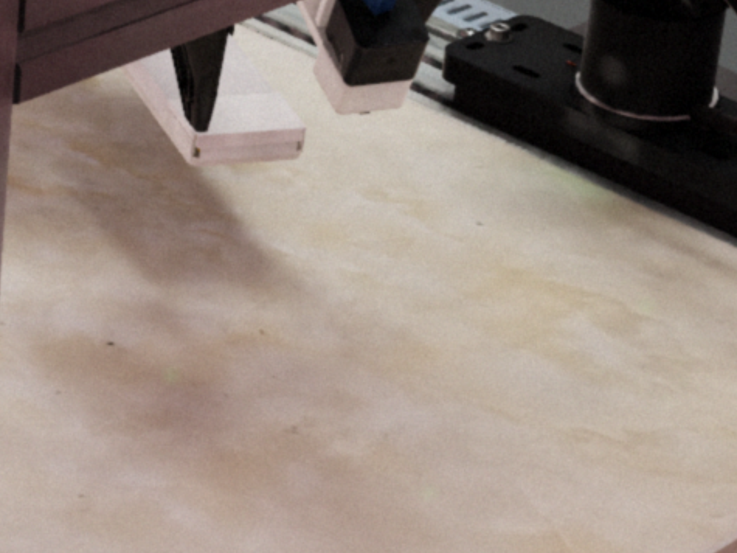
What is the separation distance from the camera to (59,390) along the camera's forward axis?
1.488 metres

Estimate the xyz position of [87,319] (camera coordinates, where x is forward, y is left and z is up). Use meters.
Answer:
(1.544, 0.119, -0.018)

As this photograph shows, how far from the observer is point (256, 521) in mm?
1415

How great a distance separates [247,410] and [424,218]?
0.664 feet

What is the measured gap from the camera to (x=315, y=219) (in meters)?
1.647

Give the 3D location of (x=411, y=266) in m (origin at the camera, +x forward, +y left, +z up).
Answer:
(1.616, -0.019, 0.004)

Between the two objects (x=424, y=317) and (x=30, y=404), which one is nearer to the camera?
(x=30, y=404)

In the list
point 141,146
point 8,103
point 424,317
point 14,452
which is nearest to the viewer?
point 8,103

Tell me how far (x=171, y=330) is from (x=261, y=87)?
14.0cm

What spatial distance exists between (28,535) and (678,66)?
454 millimetres

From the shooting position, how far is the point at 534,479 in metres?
1.465

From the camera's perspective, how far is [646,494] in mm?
1463

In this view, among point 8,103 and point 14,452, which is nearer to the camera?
point 8,103

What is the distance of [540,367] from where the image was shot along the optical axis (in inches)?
60.90

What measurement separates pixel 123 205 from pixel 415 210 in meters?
0.134

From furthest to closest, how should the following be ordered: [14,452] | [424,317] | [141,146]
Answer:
[141,146], [424,317], [14,452]

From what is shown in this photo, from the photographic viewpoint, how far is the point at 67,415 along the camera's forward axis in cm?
147.1

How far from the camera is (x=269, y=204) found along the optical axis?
1.656 meters

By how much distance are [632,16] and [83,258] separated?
11.29 inches

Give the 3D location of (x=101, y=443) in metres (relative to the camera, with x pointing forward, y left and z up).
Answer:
(1.454, 0.107, -0.067)

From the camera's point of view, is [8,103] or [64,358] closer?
[8,103]

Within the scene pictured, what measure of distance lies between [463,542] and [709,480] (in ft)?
0.397

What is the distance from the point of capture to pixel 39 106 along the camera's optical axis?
1721mm
